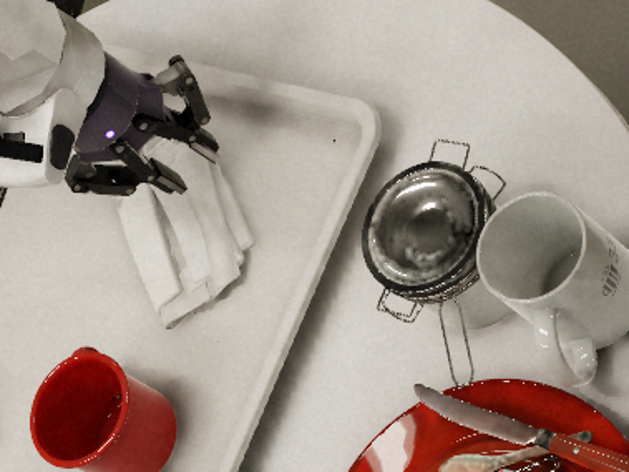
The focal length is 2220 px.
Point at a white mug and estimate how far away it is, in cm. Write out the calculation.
Pixel: (570, 268)
Edge pixels: (508, 201), (612, 343)
Size in the image = √((612 − 508)² + (343 − 201)²) = 176 px
Actual size ≈ 12.4 cm
Depth = focal length × actual size / size in the image = 2220 × 12.4 / 176 = 156.4 cm
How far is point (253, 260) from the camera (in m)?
1.738
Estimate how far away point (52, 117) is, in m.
1.578
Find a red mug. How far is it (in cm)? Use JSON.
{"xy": [88, 432], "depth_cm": 175.1}
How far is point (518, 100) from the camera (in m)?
1.655
